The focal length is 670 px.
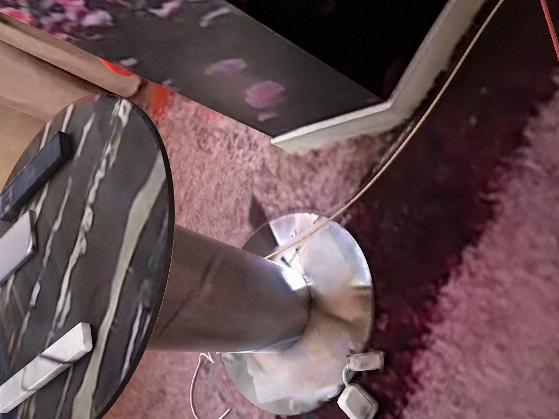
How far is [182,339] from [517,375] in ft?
1.662

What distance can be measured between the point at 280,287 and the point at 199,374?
0.363m

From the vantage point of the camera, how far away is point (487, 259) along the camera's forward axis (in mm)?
1056

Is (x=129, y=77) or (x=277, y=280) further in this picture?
(x=129, y=77)

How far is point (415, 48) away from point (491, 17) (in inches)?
5.40

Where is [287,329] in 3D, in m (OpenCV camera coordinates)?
(0.015, 0.217, 1.213)

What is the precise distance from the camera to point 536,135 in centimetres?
104.9

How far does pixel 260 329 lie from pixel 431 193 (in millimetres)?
377

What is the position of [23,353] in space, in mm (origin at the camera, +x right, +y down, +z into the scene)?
(-356, 201, 933)

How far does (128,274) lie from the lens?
0.810 m

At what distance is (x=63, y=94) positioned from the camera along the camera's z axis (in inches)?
67.88

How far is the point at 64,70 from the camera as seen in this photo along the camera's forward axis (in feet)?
5.749

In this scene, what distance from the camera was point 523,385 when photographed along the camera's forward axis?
38.32 inches

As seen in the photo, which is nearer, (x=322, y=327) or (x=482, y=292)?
(x=482, y=292)

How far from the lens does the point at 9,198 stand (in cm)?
104.3

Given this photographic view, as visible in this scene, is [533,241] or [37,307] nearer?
[37,307]

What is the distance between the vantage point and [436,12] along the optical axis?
3.740 feet
